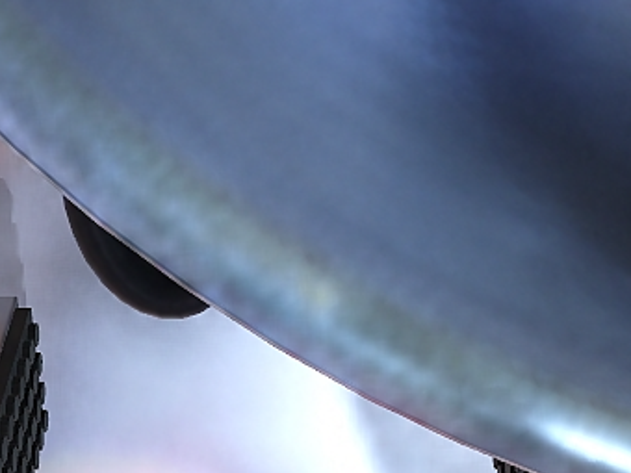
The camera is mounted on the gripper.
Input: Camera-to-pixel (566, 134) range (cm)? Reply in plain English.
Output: Looks like 15 cm.
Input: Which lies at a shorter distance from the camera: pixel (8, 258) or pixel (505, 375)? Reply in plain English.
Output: Pixel (505, 375) is nearer the lens.
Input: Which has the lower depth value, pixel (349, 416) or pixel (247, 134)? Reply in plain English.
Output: Pixel (247, 134) is nearer the lens.
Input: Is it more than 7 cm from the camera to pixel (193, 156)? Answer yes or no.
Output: yes
